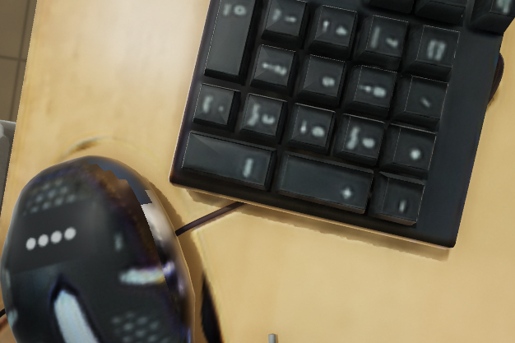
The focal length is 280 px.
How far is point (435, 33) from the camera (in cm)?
10.4
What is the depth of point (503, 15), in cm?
10.3
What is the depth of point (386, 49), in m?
0.105
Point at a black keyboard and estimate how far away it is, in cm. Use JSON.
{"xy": [317, 127], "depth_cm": 10.6}
